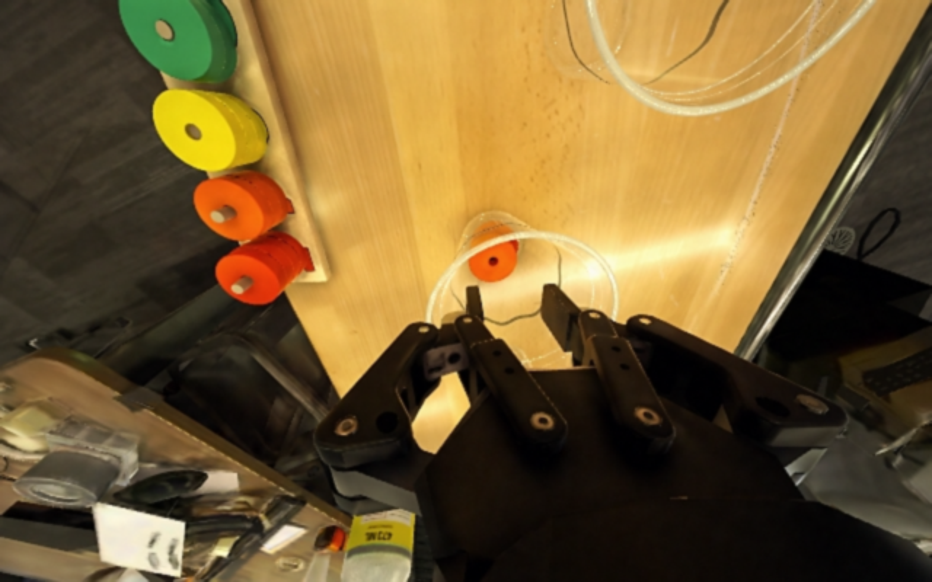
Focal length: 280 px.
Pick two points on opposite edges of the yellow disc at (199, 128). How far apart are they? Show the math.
Actual size ≈ 3.7 cm
Edge pixels: (178, 157), (220, 102)
Size in the image = √((220 - 178)² + (157 - 102)²) = 69 px
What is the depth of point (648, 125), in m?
0.189
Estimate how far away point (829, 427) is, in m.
0.068
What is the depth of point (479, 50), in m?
0.164
